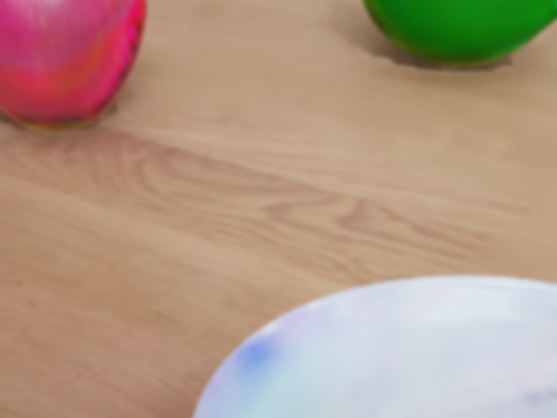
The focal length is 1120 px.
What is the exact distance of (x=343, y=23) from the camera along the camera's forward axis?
0.548m

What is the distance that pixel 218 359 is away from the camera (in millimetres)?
300

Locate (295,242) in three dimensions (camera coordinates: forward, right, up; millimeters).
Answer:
(356, 6, -11)

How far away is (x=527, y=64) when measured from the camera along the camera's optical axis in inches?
19.64

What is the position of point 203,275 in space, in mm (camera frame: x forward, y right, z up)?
(338, -23, -20)

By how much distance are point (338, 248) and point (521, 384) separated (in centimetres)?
17.4

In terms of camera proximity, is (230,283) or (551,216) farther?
(551,216)

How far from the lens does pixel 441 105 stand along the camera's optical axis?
18.00 inches

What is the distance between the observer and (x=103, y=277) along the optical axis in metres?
0.337

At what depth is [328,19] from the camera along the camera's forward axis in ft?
1.815

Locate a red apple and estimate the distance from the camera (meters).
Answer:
[62,29], 0.392 meters

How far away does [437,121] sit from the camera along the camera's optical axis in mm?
442

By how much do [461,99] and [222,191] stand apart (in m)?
0.127

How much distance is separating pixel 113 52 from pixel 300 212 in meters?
0.094

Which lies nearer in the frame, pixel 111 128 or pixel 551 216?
pixel 551 216

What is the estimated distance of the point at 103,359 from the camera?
0.299 meters

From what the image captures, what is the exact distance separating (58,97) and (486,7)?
0.574ft
